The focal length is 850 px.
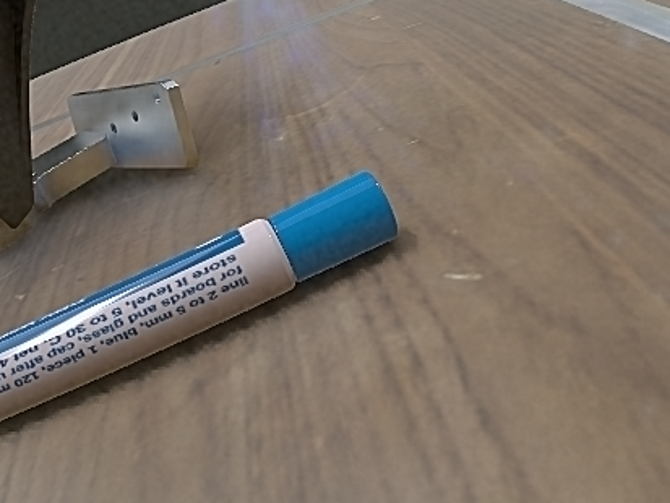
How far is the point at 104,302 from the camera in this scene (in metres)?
0.182

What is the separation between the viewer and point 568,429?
125 millimetres

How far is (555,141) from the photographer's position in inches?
8.43

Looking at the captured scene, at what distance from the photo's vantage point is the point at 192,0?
1746 mm

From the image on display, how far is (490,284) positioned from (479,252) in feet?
0.047

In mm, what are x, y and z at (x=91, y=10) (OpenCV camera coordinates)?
(-530, -511, 1727)

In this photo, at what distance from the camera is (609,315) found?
14.5cm

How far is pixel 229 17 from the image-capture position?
58.0cm

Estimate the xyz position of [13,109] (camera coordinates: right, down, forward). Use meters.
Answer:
(-0.110, -0.046, 0.273)

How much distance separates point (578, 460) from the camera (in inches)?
4.68

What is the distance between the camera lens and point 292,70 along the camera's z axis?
377mm

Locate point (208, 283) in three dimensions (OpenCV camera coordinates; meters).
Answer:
(-0.027, 0.007, 0.183)

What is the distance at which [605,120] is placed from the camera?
214 mm

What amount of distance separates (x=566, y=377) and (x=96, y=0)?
1.767 meters

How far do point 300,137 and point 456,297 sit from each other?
0.136 m
